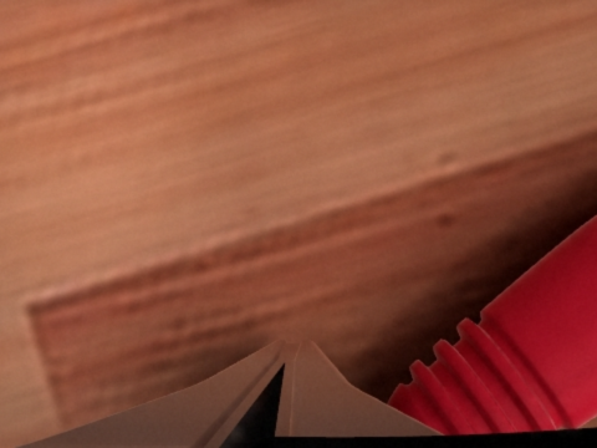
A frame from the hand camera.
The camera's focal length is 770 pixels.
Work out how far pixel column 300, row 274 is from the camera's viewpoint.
0.120m
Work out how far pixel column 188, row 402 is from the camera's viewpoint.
0.063m
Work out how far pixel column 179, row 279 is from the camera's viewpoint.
0.120m
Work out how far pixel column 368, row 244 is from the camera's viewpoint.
0.120m
